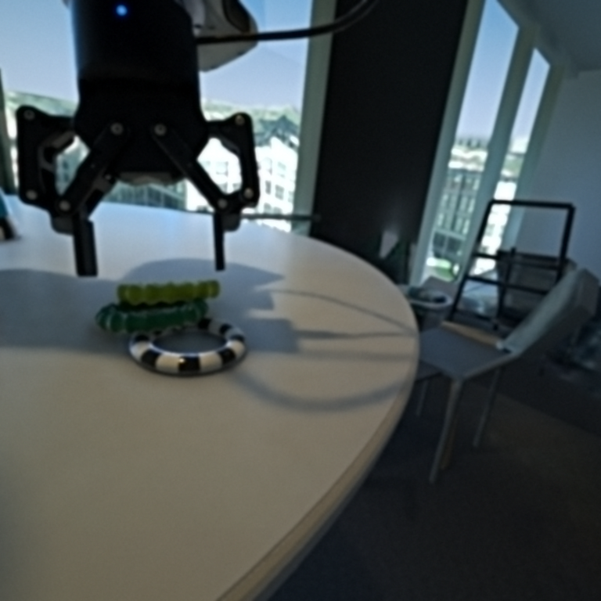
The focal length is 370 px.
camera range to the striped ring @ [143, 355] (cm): 17.9
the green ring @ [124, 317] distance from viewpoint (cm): 19.6
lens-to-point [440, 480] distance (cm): 143.4
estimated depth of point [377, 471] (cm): 144.2
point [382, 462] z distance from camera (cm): 149.4
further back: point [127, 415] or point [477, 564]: point [477, 564]
